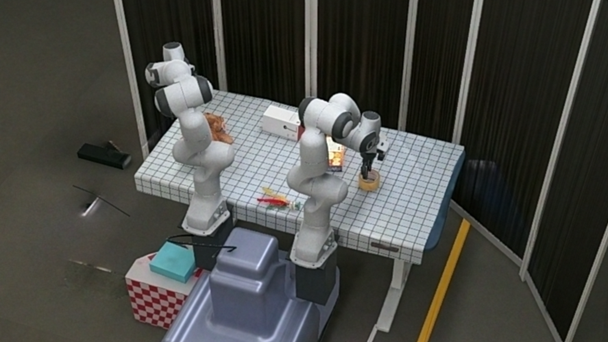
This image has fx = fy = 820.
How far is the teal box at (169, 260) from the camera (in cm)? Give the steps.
Physical span ≈ 19.8 cm
Edge pixels: (155, 255), (195, 269)
Span in the image = √((195 - 155)² + (269 - 255)²) = 42 px
Distance = focal length · physical span / span in the image = 820 · 19.8 / 42 = 386.6 cm
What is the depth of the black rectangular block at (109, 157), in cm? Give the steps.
Physical span ≈ 31.8 cm
Edge pixels: (78, 149), (129, 163)
Span in the image = √((129 - 78)² + (163 - 149)²) = 53 px
Distance = focal length · physical span / span in the image = 820 · 31.8 / 53 = 492.0 cm
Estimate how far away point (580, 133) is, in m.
3.482
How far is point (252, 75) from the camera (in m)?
4.531
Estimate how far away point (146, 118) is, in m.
4.528
